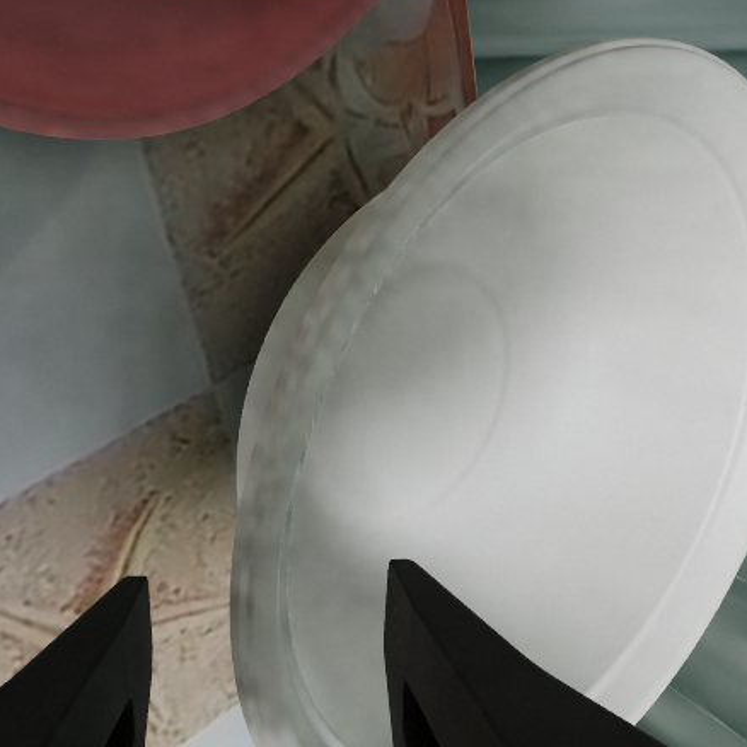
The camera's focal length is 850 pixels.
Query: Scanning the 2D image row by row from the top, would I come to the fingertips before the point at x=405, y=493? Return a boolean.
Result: False.
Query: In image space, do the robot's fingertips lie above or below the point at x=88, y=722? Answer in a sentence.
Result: In the 2D image, the robot's fingertips are above the point at x=88, y=722.
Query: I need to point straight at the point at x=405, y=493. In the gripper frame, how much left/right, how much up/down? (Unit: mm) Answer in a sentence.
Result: The in-plane displacement from the gripper axis to the point at x=405, y=493 amounts to 28 mm to the right and 25 mm down.
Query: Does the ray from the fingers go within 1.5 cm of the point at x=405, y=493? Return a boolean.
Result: false
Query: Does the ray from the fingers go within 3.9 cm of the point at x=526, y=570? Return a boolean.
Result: false
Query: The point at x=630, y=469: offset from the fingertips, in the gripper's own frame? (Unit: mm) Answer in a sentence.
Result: Measured from the fingertips in the gripper's frame, the point at x=630, y=469 lies 81 mm to the right, 27 mm down and 78 mm forward.
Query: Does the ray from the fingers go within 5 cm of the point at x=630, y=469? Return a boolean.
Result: false
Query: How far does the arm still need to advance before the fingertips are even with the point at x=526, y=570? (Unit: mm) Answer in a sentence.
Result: The gripper's remaining advance to be level with the point at x=526, y=570 is 70 mm.
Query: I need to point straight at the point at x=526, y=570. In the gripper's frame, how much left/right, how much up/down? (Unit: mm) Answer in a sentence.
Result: In the gripper frame, pointing the fingers straight at the point at x=526, y=570 calls for a shift of 58 mm to the right and 48 mm down.
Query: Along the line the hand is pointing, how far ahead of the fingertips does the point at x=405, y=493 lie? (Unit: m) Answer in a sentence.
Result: The gripper's remaining advance to be level with the point at x=405, y=493 is 0.065 m.
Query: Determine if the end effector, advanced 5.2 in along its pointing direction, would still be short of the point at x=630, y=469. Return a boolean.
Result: false
